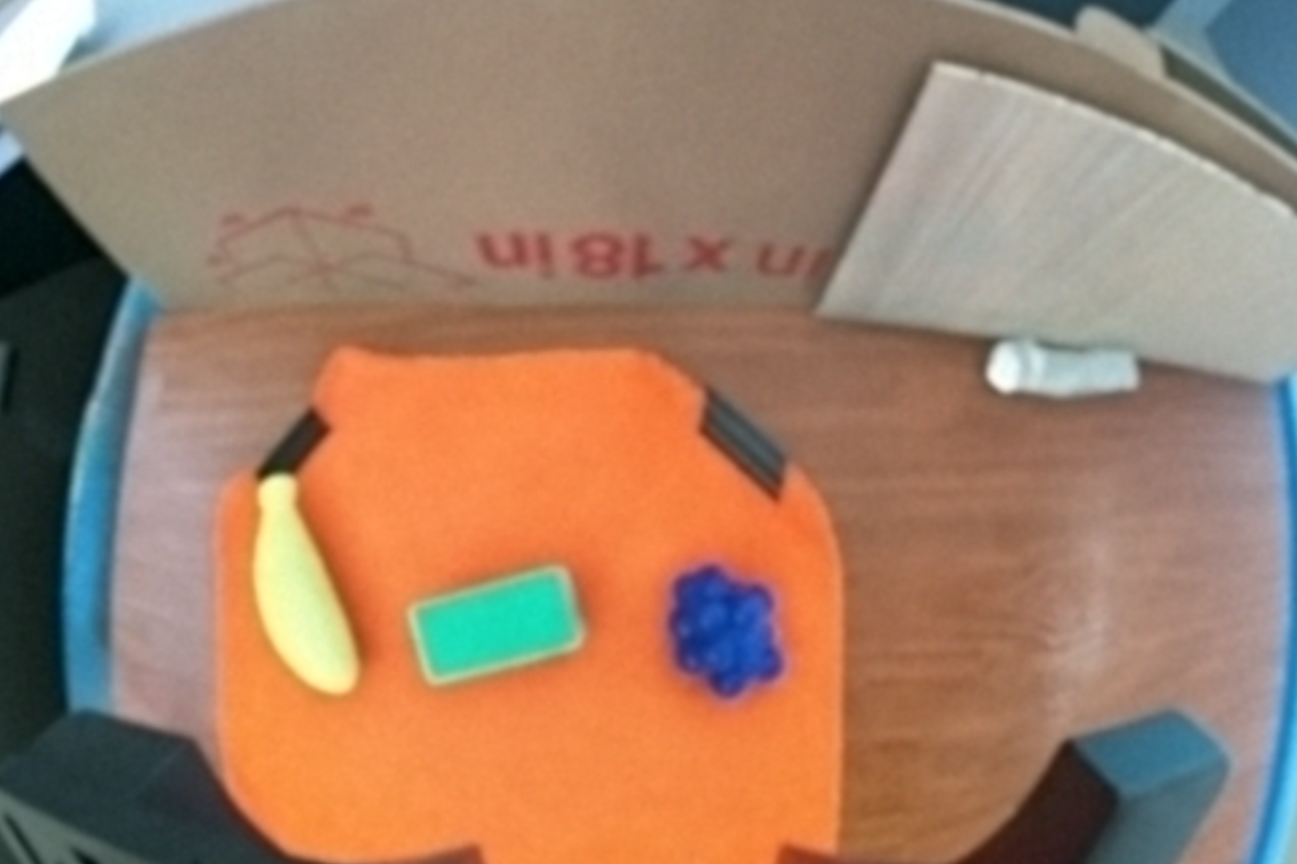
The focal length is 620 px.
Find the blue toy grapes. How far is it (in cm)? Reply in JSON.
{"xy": [707, 637], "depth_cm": 23.2}
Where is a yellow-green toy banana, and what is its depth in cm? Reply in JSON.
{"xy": [319, 651], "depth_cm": 22.0}
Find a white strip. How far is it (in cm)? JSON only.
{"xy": [1049, 378], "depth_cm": 27.6}
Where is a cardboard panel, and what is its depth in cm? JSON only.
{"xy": [183, 156], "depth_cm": 16.9}
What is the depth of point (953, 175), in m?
0.180
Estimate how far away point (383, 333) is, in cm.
27.9
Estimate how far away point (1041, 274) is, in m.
0.225
